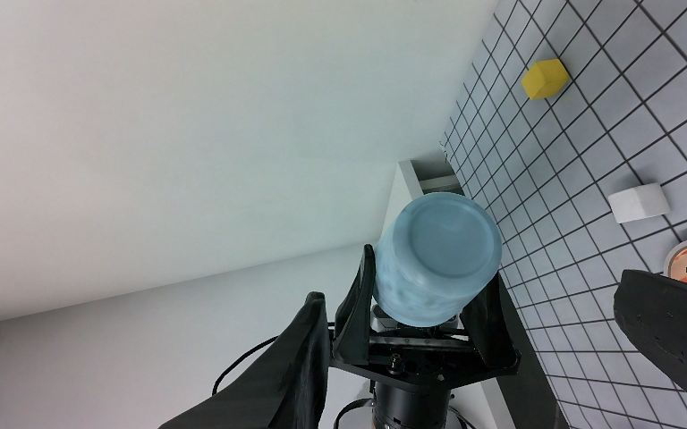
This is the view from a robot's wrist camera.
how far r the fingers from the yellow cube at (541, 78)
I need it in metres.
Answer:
roughly 0.403 m
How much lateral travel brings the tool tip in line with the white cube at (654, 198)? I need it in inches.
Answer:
right 10.2 in
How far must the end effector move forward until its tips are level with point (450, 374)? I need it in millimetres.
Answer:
roughly 81 mm
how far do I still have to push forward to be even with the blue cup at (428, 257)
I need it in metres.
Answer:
roughly 0.048 m
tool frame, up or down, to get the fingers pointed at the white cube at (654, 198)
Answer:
down
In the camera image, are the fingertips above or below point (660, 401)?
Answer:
above
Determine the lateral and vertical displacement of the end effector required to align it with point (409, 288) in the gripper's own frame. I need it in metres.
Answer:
left 0.012 m, down 0.024 m
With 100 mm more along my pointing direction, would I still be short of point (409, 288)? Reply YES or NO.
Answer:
NO
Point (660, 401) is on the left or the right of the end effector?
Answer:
right
